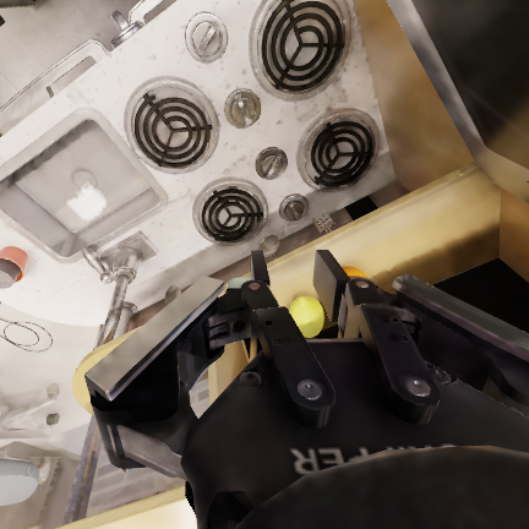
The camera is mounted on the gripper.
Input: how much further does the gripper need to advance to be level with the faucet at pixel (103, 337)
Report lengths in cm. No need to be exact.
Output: 21 centimeters
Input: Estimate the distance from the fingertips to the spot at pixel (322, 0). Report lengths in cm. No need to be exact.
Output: 39 centimeters
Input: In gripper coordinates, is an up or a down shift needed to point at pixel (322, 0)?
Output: up
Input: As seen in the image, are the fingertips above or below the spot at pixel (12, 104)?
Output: below
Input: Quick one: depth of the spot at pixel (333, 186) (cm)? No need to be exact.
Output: 54 centimeters
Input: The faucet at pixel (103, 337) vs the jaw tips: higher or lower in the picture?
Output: lower
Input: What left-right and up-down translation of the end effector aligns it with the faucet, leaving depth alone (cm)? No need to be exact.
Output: left 22 centimeters / down 22 centimeters
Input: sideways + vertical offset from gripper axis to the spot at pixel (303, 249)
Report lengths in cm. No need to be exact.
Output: right 4 centimeters / down 5 centimeters
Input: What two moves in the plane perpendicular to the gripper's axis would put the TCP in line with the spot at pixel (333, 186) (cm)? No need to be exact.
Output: right 14 centimeters / down 4 centimeters
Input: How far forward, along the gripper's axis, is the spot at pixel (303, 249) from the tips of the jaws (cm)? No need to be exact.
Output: 14 centimeters
